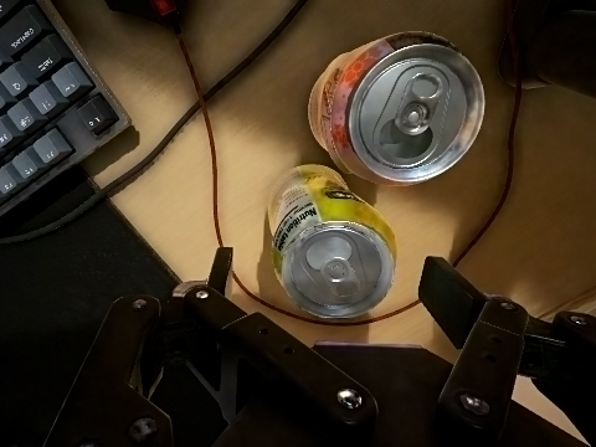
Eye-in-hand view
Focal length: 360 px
Prompt: Say which is nearer to the lens: the keyboard cable located at (72, 216) or point (399, 55).
1: the keyboard cable located at (72, 216)
2: point (399, 55)
Response: 2

Prompt: depth check: the yellow soda can located at (342, 245) beyond the mouse cable located at (517, 82)?
1: No
2: Yes
Response: 1

Prompt: Camera distance of point (203, 432)?
1: 352 mm
2: 160 mm
3: 1691 mm
4: 771 mm
Response: 1

Prompt: distance from camera to point (550, 25)?
1: 106 mm
2: 226 mm
Response: 2

